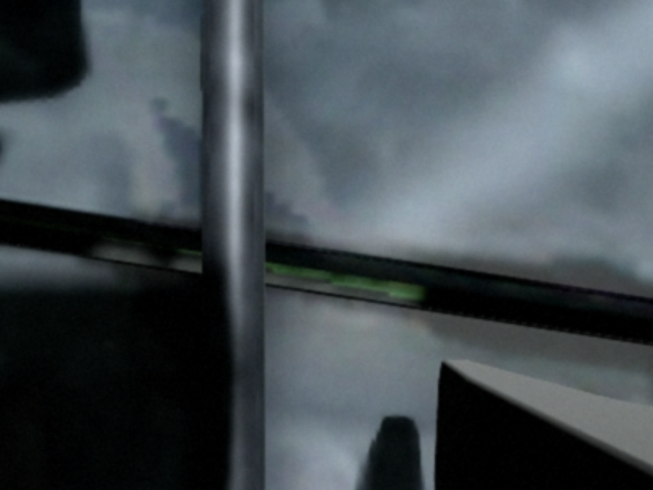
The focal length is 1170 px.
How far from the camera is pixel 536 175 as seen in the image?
0.445 ft

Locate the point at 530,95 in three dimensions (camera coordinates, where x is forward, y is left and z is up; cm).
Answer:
(13.7, -2.4, 1.7)

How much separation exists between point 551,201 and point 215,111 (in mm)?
40

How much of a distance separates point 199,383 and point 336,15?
46mm

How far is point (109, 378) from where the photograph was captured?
130 mm

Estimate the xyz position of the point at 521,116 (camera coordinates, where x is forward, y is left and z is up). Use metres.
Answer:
(0.137, -0.023, 0.015)

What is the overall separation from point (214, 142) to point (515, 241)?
3.6 cm

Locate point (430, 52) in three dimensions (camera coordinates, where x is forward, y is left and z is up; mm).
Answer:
(138, -12, 23)

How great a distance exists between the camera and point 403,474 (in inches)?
5.08

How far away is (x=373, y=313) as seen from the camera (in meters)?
0.13

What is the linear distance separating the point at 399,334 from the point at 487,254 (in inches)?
0.54

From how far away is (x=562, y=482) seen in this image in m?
0.06

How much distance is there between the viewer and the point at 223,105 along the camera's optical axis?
129 millimetres

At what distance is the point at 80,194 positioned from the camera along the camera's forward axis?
0.440ft

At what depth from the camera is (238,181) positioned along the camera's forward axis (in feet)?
0.42

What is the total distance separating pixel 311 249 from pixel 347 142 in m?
0.01

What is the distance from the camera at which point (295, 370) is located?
13.1 centimetres
